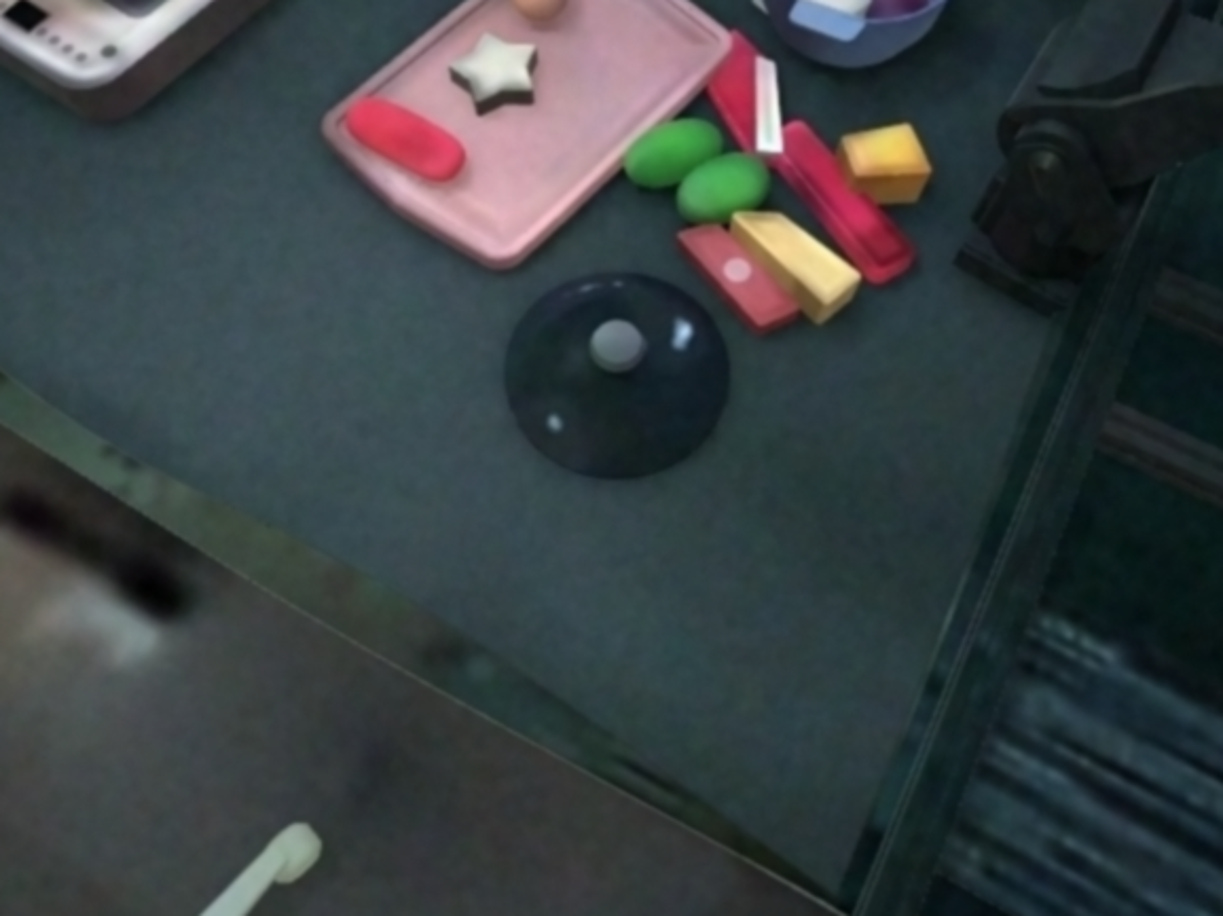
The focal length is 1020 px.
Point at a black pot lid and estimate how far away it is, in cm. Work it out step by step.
Pixel: (652, 360)
Edge pixels: (504, 376), (729, 376)
Span in pixels = 729 - 504 = 225 px
Actual span ≈ 11.9 cm
Depth = focal length * actual span / span in pixels = 1020 * 11.9 / 225 = 53.9 cm
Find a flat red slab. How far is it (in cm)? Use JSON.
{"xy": [822, 174], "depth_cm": 58.8}
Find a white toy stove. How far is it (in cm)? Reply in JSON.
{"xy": [111, 77], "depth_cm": 58.2}
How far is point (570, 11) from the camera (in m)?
0.642
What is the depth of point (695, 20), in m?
0.640
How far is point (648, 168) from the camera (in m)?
0.574
